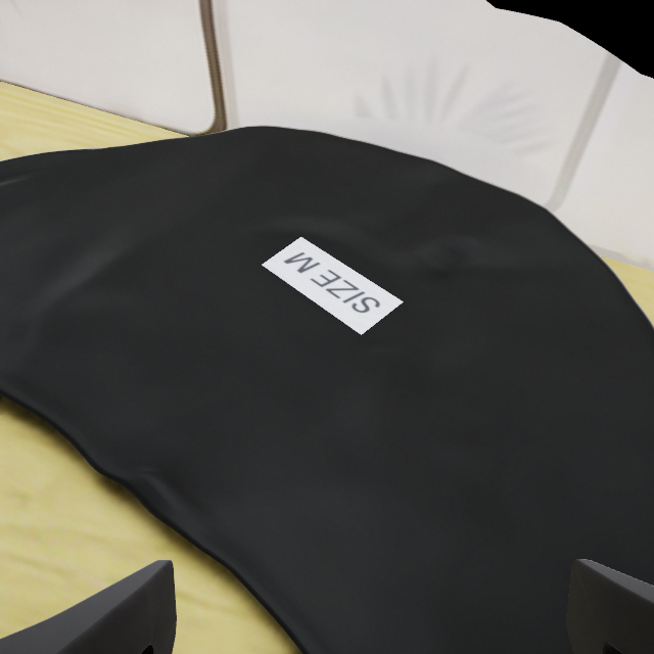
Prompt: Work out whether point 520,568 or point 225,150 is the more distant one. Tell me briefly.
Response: Point 225,150 is deeper.

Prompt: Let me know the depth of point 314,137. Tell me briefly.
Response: The camera is 13.7 in from point 314,137.

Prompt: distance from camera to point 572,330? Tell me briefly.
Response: Its depth is about 10.6 in.

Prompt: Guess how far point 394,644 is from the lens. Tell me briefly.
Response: That's 7.4 in.

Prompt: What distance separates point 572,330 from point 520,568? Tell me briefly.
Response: Around 4.1 in, point to point.

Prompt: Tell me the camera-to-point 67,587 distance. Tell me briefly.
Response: The camera is 8.2 in from point 67,587.

